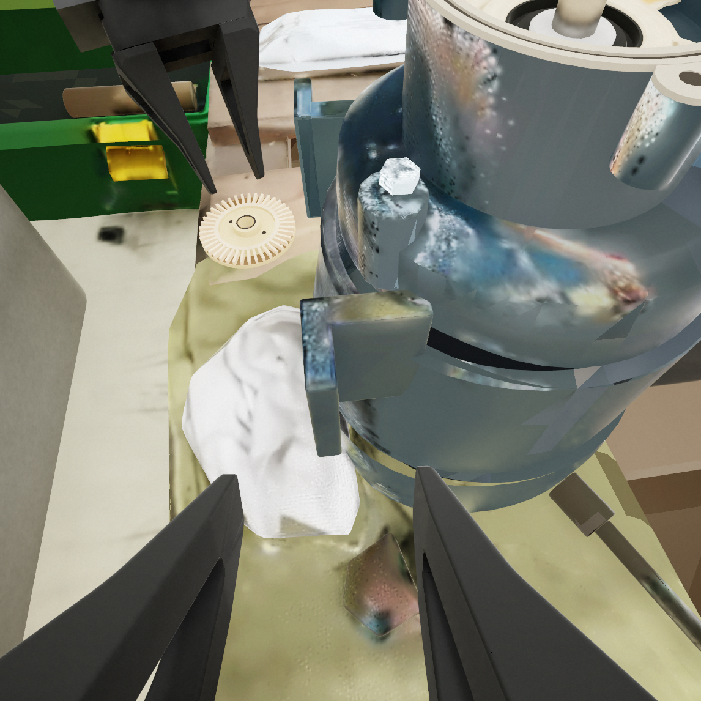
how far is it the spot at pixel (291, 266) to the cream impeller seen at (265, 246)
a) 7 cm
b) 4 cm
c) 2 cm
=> c
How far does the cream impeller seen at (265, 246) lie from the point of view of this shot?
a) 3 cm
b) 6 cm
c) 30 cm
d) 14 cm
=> c
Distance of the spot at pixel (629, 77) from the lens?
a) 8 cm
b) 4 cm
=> a
